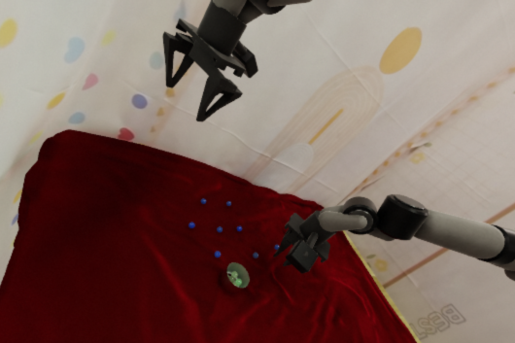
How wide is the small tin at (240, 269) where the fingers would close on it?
2.3 inches
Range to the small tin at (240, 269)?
18.9 inches
